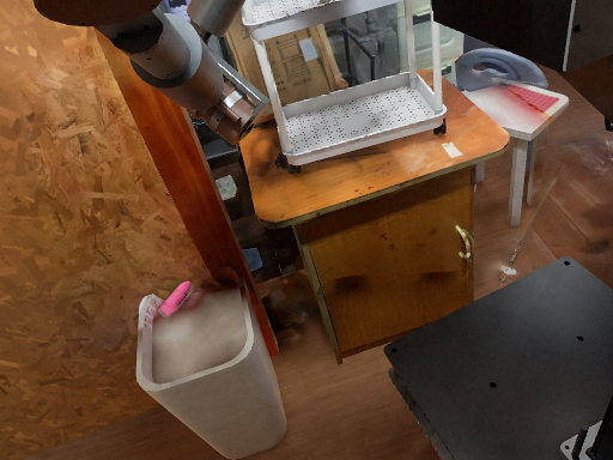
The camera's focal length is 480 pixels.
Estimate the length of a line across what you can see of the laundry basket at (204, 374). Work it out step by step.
Actual size: about 29.1 cm
Edges: (144, 390), (266, 349)
Size in pixels = sqrt((266 - 144)^2 + (390 - 349)^2) = 129 px
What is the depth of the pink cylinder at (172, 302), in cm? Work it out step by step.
Actual size: about 10.3 cm
Edges: (162, 314), (190, 282)
Size in pixels = sqrt((190 - 162)^2 + (314 - 282)^2) = 43 px
Depth = focal length * actual size / size in pixels = 480 * 10.3 / 43 = 115.0 cm
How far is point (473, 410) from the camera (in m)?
0.853
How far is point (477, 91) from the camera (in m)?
1.562
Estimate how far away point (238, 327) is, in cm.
109.2
